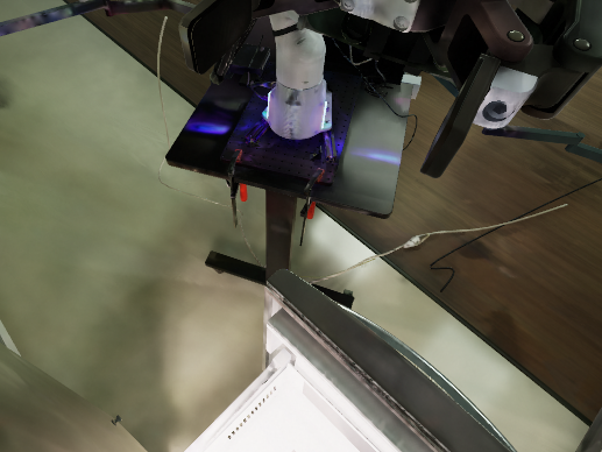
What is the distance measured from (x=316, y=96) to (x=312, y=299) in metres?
0.48

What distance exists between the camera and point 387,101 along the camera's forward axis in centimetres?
124.1

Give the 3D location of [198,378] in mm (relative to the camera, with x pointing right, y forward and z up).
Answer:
(-389, 1455, -548)

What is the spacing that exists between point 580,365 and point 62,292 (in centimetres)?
201.3

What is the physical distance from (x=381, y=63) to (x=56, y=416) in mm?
1210

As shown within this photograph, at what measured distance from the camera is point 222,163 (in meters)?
1.05

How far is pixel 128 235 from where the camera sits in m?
1.76

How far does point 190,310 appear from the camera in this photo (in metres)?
1.59

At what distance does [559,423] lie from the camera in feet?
4.97

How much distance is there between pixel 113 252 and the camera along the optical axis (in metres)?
1.70

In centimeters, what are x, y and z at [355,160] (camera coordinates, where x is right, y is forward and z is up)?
(12.8, 109.2, 17.5)

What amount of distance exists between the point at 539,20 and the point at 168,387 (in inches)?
60.34

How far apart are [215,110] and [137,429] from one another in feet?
3.55

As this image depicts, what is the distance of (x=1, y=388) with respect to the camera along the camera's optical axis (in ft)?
0.81

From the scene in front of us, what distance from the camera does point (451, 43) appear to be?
15.7cm

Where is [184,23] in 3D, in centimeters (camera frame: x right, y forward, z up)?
(-4.1, 13.2, 6.8)

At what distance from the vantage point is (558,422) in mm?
1516
